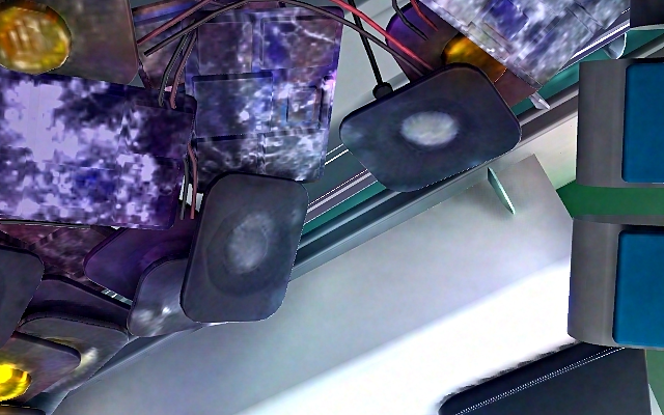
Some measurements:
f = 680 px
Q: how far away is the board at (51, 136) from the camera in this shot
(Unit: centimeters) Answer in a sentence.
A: That's 17.5 centimetres.
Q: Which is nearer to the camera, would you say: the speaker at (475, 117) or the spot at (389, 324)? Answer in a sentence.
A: The speaker at (475, 117) is in front.
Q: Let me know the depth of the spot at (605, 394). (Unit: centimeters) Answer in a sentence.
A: I'd estimate 28.3 centimetres.
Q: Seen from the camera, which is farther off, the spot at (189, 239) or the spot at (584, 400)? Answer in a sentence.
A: The farther one is the spot at (584, 400).
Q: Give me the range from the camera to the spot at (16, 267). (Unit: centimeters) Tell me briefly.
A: 20.2 centimetres from the camera.
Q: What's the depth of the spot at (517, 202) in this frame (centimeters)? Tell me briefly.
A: Roughly 23.6 centimetres.
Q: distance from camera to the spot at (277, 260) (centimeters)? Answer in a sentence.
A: It's roughly 22.1 centimetres from the lens.
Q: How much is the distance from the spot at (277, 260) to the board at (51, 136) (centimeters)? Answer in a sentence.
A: My estimate is 8.0 centimetres.
